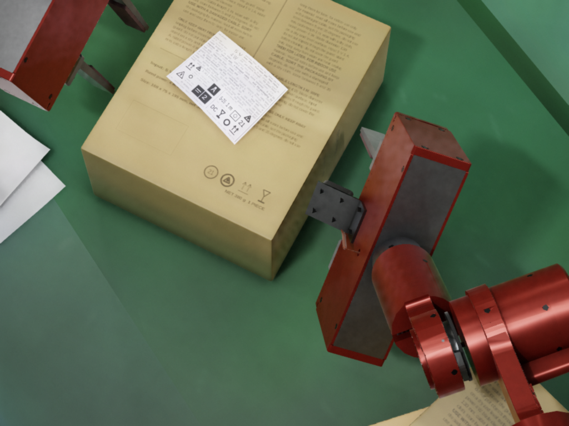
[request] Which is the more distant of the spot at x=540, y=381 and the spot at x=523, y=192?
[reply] The spot at x=523, y=192
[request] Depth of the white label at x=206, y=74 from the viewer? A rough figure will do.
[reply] About 107 centimetres
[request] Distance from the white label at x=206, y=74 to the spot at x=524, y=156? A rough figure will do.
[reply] About 28 centimetres
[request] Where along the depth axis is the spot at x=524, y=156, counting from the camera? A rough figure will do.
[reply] About 114 centimetres
